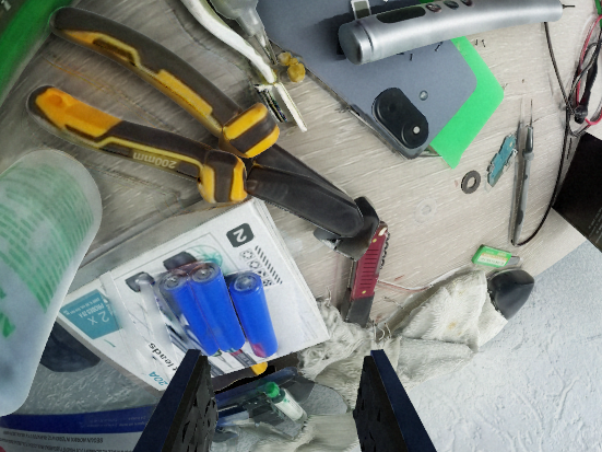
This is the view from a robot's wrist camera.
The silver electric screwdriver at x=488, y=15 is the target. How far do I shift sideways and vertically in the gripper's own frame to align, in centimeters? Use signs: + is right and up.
10.6, 14.8
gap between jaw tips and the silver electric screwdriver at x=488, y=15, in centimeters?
19.2
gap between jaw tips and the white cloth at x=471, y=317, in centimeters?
24.5
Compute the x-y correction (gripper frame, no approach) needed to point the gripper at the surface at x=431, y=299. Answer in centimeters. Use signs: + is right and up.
12.6, -5.2
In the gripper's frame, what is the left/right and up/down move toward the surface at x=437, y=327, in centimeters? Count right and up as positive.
13.1, -7.4
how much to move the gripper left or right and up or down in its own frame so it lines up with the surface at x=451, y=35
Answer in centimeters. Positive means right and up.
8.2, 13.1
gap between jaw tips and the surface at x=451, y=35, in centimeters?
16.8
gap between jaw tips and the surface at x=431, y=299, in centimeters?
20.3
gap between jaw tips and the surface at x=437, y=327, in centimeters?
20.3
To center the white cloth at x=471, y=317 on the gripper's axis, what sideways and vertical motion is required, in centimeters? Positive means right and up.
17.8, -7.6
